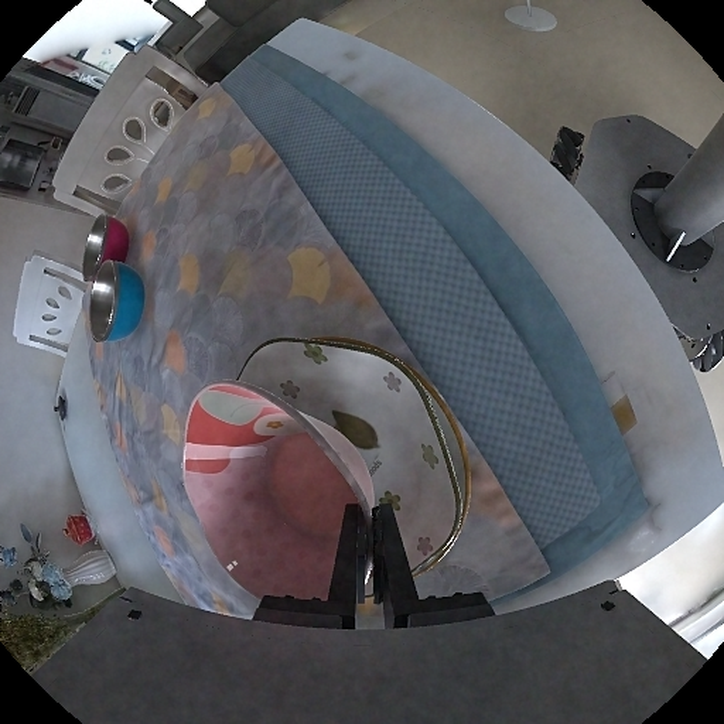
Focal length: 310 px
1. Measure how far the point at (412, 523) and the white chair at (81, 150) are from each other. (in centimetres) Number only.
83.3
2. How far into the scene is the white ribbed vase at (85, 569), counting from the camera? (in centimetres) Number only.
48.3
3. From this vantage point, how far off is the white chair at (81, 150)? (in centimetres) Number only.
35.2
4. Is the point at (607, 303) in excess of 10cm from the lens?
yes
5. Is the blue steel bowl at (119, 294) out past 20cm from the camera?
yes
